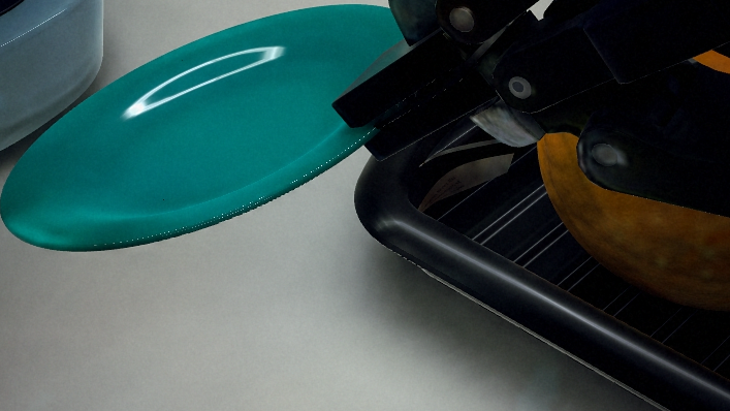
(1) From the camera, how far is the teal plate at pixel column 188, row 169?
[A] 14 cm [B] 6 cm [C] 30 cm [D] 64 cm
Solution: C
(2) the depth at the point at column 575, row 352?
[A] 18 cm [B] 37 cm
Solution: B
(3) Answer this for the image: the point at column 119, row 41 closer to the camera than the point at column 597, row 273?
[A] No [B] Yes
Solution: A
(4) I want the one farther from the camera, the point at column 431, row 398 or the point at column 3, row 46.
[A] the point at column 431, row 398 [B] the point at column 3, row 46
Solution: B
